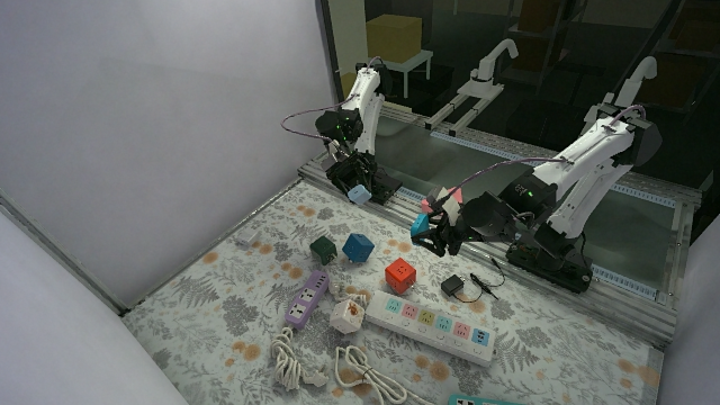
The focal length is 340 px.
Prompt: What's the front-to-back distance from the white power strip seen at (473, 339) to the dark blue plug adapter seen at (360, 252), relative to the camera?
Response: 17.8 centimeters

Prompt: What depth would a depth sensor at the camera report for the red plug adapter seen at (397, 273)?
Response: 87.0 centimeters

Prompt: Which is closer to the camera if you compare the white cube plug adapter seen at (341, 316) and point (186, 271)?
Response: the white cube plug adapter seen at (341, 316)

Prompt: Can you tell how far the purple power strip seen at (295, 317) is from the camera?
Response: 83.6 centimeters

Prompt: Of point (212, 402) and the dark green plug adapter seen at (320, 252), which one is farther from the camera?
Response: the dark green plug adapter seen at (320, 252)

